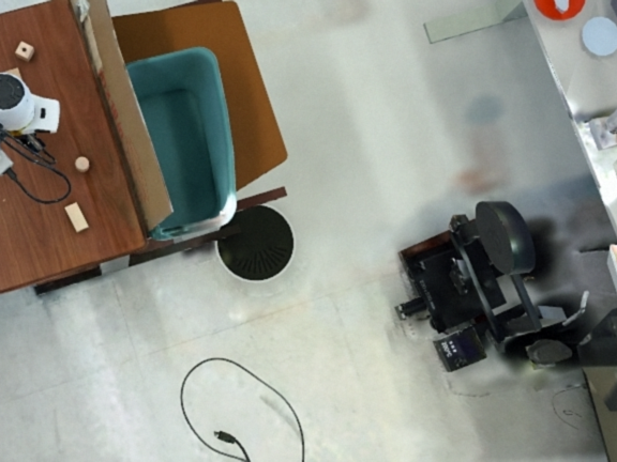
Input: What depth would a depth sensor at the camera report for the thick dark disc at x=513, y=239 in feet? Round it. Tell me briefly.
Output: Its depth is about 9 ft.
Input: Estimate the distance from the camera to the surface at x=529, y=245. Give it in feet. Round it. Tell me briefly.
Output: Estimated at 9 ft.
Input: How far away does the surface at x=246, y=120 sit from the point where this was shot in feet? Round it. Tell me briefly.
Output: Roughly 9 ft from the viewpoint.
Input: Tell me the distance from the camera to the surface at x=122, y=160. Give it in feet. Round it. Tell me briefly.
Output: It's about 8 ft away.
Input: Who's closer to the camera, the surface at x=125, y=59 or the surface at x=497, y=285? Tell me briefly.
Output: The closer one is the surface at x=125, y=59.
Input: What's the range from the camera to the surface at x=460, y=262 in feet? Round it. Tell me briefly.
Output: Its depth is about 10 ft.
